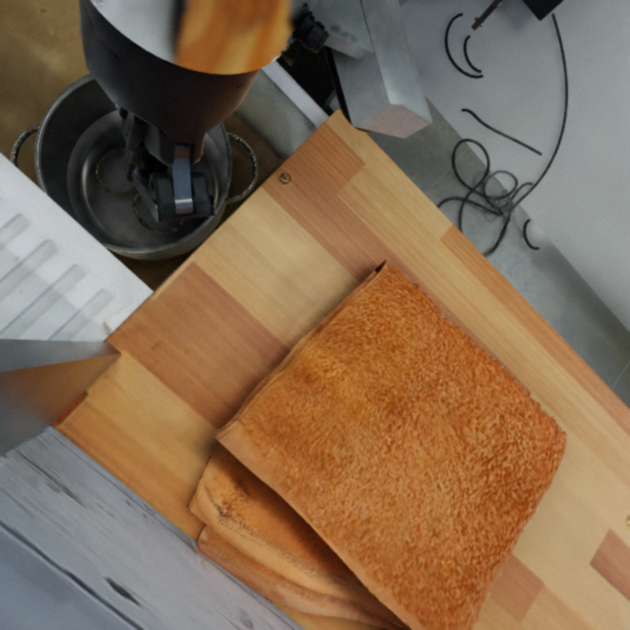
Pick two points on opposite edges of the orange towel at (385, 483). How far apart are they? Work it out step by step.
Real size: about 18.8 cm
Opposite edges: (277, 603), (498, 360)
Apparent size = sqrt((498 - 277)^2 + (603 - 360)^2) = 328 px
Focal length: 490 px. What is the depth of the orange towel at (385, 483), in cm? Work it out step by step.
Distance = focal length * real size / apparent size = 490 * 18.8 / 328 = 28.1 cm
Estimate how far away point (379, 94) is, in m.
0.20
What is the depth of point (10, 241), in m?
0.25
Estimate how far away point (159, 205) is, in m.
0.25
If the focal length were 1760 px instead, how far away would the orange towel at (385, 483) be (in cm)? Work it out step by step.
Distance = focal length * real size / apparent size = 1760 * 18.8 / 328 = 100.9 cm
